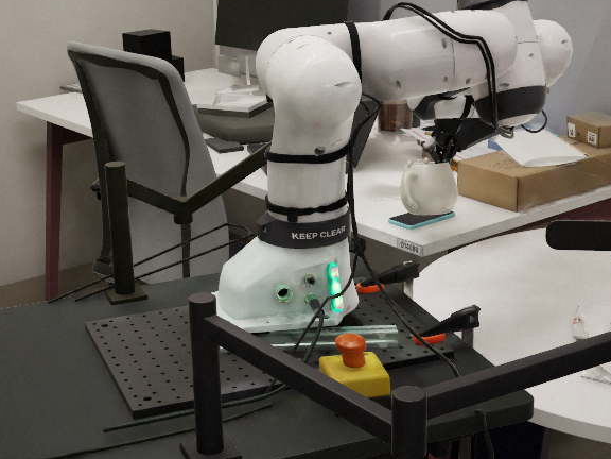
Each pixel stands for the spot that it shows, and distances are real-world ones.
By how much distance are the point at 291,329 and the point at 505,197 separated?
3.393 feet

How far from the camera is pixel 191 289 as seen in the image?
1870 mm

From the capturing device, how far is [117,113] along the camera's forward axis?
2.597 metres

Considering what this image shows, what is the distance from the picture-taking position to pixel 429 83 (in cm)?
159.1

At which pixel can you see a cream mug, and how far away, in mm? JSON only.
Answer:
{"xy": [420, 180], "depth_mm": 2306}

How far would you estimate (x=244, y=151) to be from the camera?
3062 mm

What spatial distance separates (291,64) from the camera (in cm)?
149.8

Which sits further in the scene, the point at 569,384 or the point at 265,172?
the point at 265,172

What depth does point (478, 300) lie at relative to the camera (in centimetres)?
206.8

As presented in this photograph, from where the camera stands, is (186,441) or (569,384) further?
(569,384)

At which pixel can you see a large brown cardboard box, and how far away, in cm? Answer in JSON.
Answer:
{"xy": [518, 189], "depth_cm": 251.0}

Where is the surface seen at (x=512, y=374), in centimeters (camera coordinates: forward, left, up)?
(109.4, -19.4, -13.5)

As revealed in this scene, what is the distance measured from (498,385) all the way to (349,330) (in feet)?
1.815

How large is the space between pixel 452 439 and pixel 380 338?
0.181 meters

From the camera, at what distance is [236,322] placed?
1611 millimetres

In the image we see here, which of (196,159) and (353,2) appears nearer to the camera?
(196,159)

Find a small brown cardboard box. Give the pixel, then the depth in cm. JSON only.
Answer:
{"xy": [601, 126], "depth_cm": 268.3}

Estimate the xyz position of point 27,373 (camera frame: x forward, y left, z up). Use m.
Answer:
(1.595, 0.384, -0.198)

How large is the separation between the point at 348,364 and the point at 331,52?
397 mm

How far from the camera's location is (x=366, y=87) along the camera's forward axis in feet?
5.317
